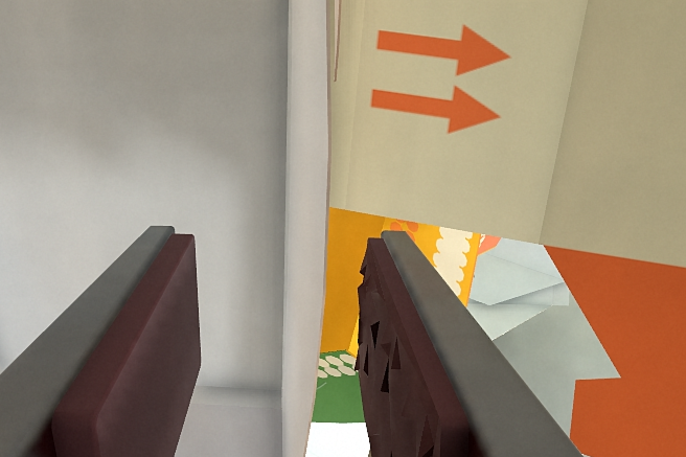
Input: To point the jaws dead-on at the spot at pixel <60, 68>, how much should they move horizontally and vertically in the end effector's frame? Give it in inches.
Output: left 2.2in / up 1.2in
Input: does the tool need to go right to center on the spot at pixel <681, 367>
Output: yes
Input: how far forward must the claw go to be level with the spot at pixel <681, 367>
Give it in inches.
Output: 1.2in
